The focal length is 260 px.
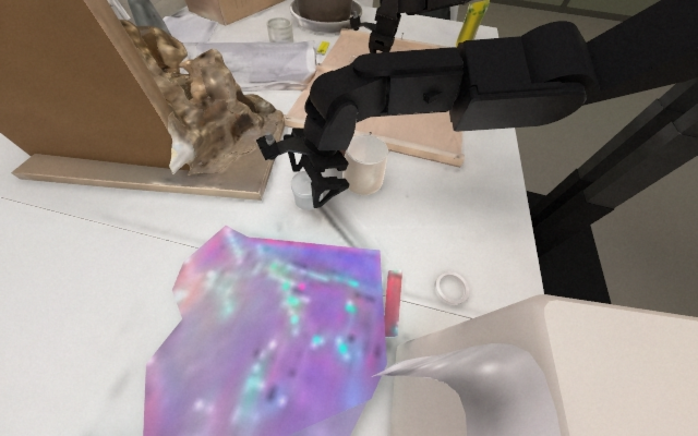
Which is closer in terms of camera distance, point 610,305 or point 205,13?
point 610,305

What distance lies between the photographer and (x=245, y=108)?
562 millimetres

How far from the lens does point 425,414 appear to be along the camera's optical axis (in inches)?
10.28

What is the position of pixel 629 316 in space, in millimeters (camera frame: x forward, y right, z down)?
(160, 172, 60)

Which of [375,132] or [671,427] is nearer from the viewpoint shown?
[671,427]

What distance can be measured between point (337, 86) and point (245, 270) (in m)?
0.313

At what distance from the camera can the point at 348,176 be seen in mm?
533

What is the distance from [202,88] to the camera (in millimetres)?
505

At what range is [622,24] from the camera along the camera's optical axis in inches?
14.08

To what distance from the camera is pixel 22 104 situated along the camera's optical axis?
0.439 metres

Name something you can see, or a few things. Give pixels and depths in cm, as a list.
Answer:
- white thin tape ring (467, 291): 44.6 cm

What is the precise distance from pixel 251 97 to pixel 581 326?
672 mm

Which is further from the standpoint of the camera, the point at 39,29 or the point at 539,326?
the point at 39,29

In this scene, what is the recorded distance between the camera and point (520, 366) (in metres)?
0.141

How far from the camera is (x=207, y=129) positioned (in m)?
0.530

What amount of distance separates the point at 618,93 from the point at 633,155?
43.5 cm

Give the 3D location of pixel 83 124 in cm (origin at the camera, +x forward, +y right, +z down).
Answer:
(46.4, -47.1, -16.5)

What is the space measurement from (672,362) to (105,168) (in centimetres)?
80.1
